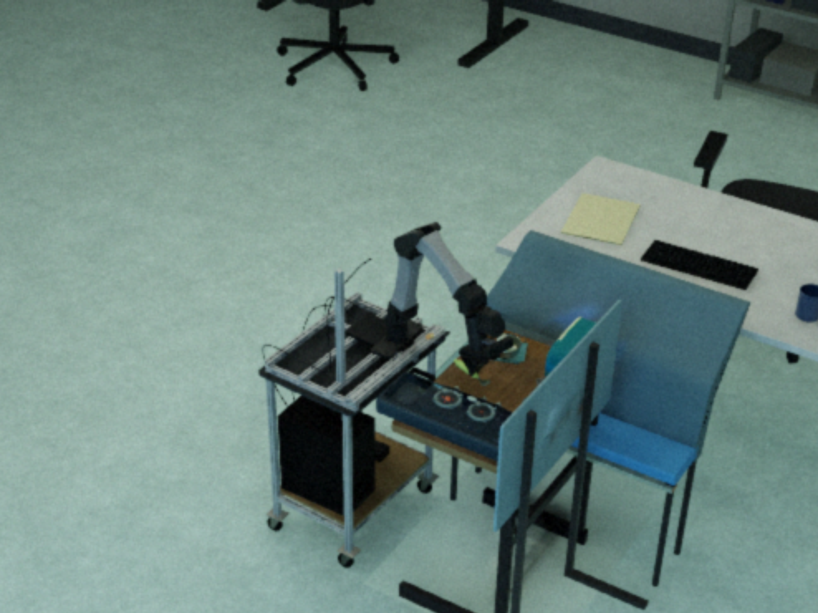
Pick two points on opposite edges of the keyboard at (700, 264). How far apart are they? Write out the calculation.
Actual span ≈ 35.8 cm
Endpoints: (647, 249), (753, 279)
Span in the image = √((753 - 647)² + (279 - 249)²) = 110 px
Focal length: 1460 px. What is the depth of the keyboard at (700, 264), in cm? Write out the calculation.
Distance from the camera = focal length × actual span / span in the image = 1460 × 35.8 / 110 = 475.2 cm
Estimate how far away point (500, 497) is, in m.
3.89
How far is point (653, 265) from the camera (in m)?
4.76
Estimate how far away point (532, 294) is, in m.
4.57
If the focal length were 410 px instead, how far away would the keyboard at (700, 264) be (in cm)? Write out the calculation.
Distance from the camera = focal length × actual span / span in the image = 410 × 35.8 / 110 = 133.4 cm
